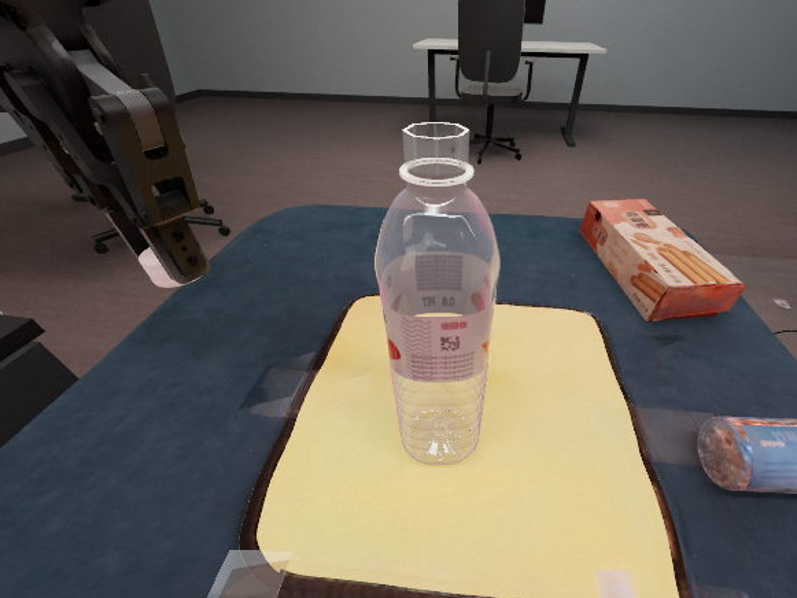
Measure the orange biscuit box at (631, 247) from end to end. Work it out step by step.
True span ≈ 23.0 cm
Opposite edges: (586, 209), (712, 316)
Apparent span = sqrt((712 - 586)^2 + (316 - 209)^2) = 165 px
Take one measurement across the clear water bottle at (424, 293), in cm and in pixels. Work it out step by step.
True span ≈ 5.7 cm
Opposite edges: (379, 293), (496, 293)
Apparent span = 496 - 379 = 117 px
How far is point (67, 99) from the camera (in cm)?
14.8
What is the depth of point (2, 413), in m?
0.352
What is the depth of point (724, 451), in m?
0.256
